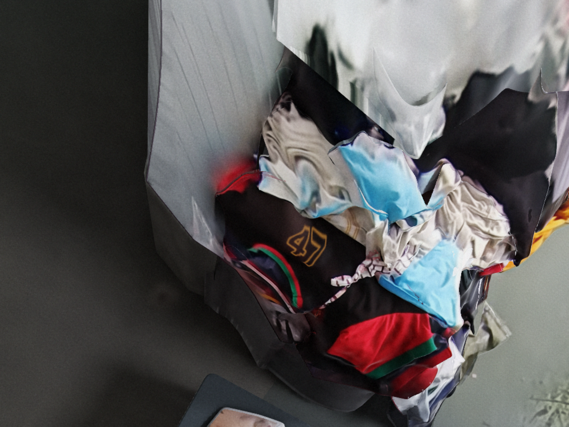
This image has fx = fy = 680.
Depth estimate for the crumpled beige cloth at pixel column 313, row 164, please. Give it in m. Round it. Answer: 1.5 m
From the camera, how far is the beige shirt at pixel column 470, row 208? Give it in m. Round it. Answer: 1.6 m
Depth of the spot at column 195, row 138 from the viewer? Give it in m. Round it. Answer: 1.6 m
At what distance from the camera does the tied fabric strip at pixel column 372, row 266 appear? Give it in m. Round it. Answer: 1.4 m
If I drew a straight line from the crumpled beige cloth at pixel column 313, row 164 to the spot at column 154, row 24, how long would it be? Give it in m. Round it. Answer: 0.5 m
